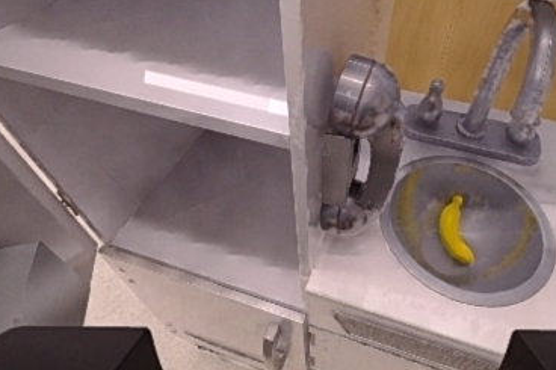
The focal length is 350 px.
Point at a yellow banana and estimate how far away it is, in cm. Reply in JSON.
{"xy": [450, 222], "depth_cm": 37.3}
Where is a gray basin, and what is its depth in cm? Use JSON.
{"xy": [490, 281], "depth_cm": 33.6}
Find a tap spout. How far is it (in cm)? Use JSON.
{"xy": [547, 49], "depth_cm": 23.7}
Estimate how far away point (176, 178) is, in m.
0.45
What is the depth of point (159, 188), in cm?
44.1
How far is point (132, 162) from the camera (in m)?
0.39
